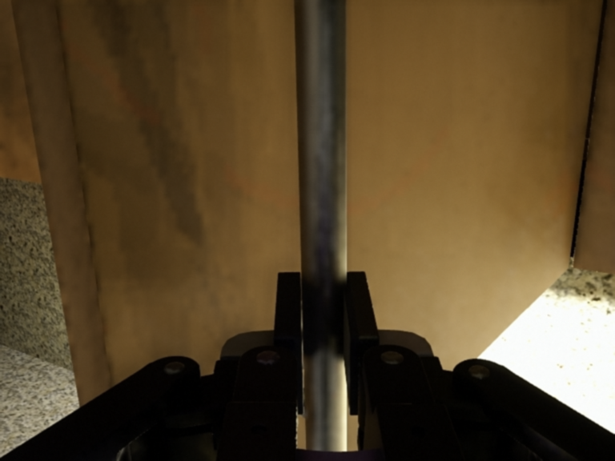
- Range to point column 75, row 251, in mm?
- 141 millimetres
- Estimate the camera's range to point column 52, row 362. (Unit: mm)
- 1471 millimetres
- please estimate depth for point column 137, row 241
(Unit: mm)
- 146 millimetres
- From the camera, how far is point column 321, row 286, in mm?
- 153 millimetres
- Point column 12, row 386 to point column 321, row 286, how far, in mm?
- 1449 millimetres
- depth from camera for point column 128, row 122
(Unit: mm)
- 138 millimetres
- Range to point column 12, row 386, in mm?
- 1380 millimetres
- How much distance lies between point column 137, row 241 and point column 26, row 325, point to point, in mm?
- 1507 millimetres
